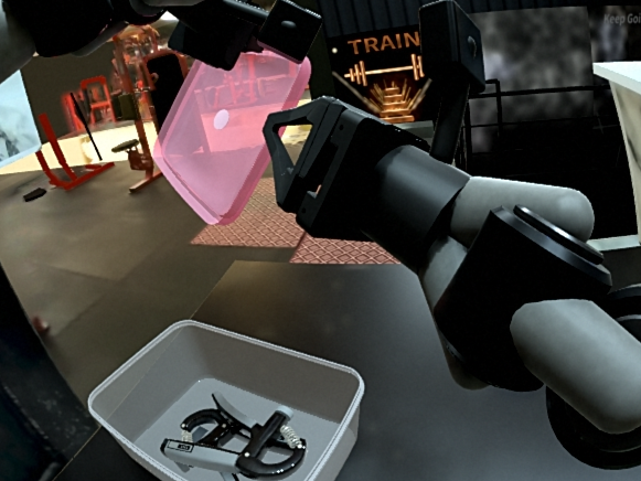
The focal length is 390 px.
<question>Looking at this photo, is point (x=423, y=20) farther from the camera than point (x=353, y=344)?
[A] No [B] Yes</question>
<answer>A</answer>
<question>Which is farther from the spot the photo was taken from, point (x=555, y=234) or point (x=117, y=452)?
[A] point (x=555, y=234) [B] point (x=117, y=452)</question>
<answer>B</answer>
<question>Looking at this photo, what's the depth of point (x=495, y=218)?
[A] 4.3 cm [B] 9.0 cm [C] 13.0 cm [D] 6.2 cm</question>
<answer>C</answer>
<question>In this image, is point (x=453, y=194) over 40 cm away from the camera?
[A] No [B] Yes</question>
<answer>A</answer>
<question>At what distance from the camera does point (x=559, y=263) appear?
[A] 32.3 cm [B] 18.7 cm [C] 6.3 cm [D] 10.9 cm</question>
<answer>D</answer>
